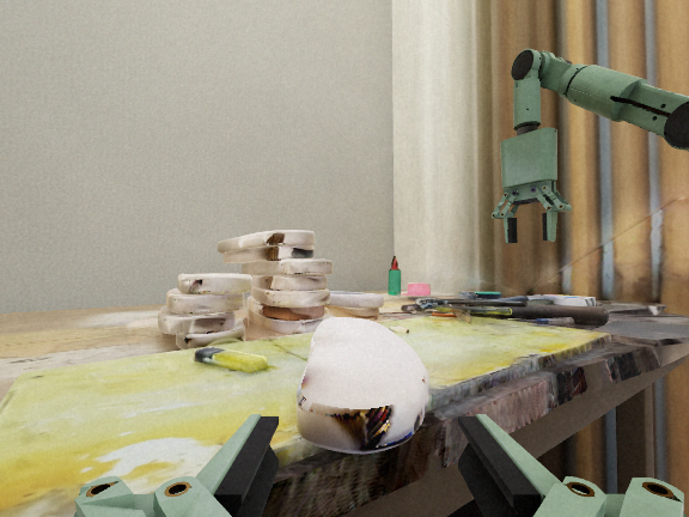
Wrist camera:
Please say if the yellow oblong block is on the left or right of the tool. Format: JSON Answer: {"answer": "left"}
Can you tell me how I should move the hand, sideways, vertically and forward or back, to get to the spot at pixel [32, 436], in cm? Format: JSON Use signs: + is left and down and forward. Answer: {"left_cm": 18.0, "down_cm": 1.9, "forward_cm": 3.2}
Tell me whether the jaws would still fall short of the spot at pixel [254, 328] once pushed 90cm along their axis. Format: JSON Answer: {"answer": false}
